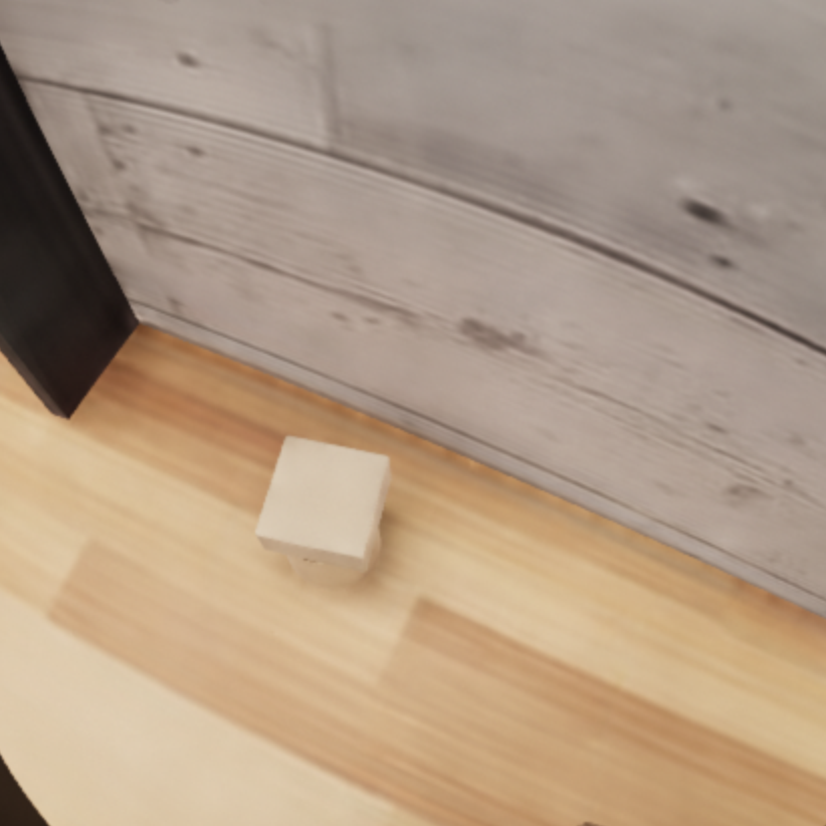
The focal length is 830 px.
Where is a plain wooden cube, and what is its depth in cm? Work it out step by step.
Location: (334, 515)
Edges: (309, 560), (338, 446)
Apparent span = sqrt((338 - 309)^2 + (560 - 446)^2) = 118 px
Real span: about 3.0 cm
Distance = focal length * real span / apparent span = 830 * 3.0 / 118 = 21.1 cm
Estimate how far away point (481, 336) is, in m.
0.190
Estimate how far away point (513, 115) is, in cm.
12.2
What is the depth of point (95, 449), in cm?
26.0
